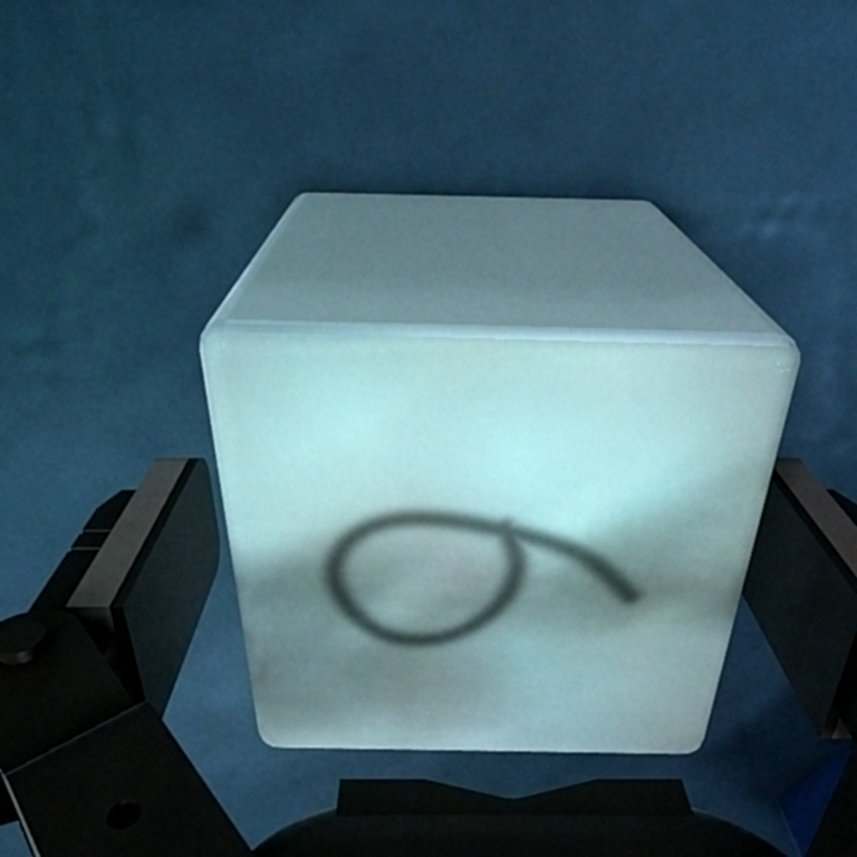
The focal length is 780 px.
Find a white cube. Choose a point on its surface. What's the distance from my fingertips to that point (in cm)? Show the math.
Where the fingertips would meet: pixel (472, 485), depth ≈ 13.2 cm
White cube: pixel (557, 437), depth ≈ 9.3 cm
Forward = object depth − fingertip depth = 9.3 − 13.2 = -3.9 cm
Right of the fingertips ≈ 0.8 cm
Down from the fingertips ≈ -0.9 cm
Total distance = √(forward² + right² + down²) = √((-3.9)² + 0.8² + (-0.9)²) = 4.1 cm
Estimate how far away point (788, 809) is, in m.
0.23
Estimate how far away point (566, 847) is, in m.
0.06
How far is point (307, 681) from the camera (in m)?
0.11
